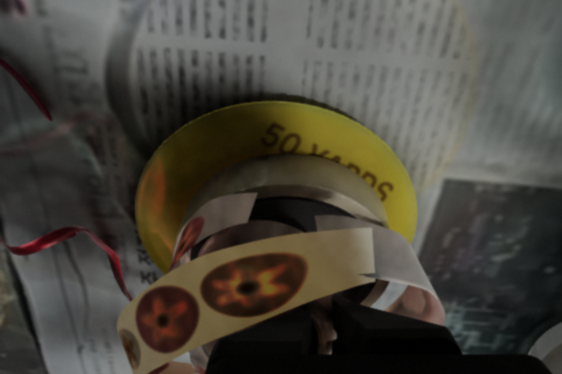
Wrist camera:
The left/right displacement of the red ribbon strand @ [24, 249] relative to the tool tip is 12 centimetres left.
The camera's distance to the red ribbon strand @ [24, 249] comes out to 20 centimetres.
